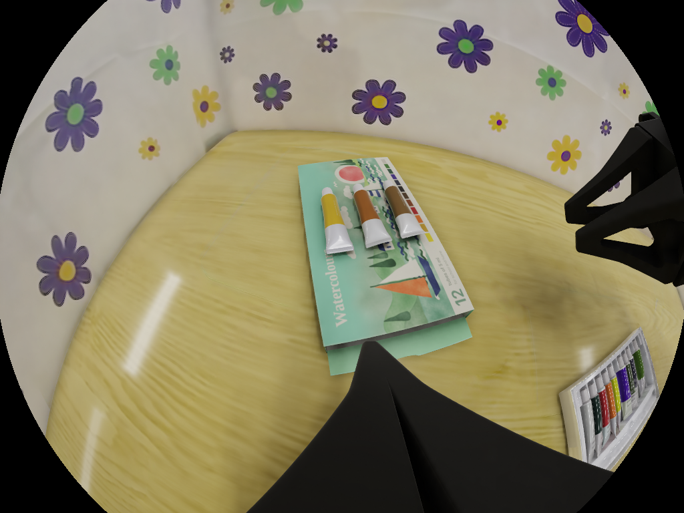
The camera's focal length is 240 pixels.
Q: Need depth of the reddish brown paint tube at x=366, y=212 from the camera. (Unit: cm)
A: 17.2
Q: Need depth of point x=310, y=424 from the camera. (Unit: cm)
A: 11.1
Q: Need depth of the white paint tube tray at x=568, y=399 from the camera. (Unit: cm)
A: 9.3
